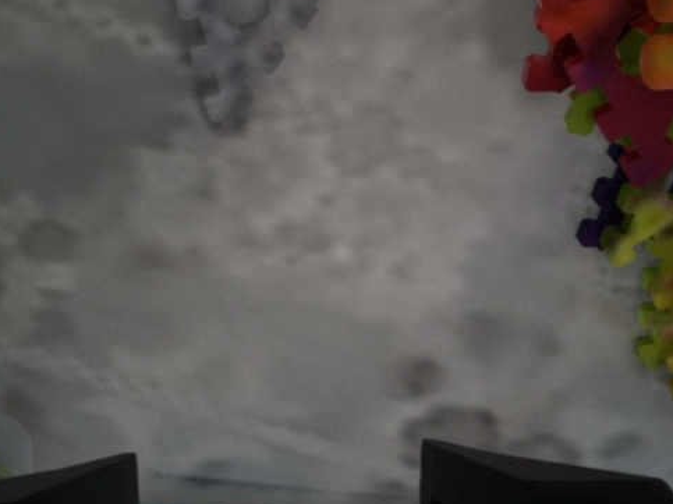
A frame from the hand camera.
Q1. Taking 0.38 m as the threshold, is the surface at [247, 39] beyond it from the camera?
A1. No

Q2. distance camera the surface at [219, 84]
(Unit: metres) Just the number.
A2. 0.262

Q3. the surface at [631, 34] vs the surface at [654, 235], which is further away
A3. surface at [654, 235]

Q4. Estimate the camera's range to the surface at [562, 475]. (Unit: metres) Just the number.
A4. 0.126

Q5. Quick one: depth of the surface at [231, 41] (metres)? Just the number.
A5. 0.255

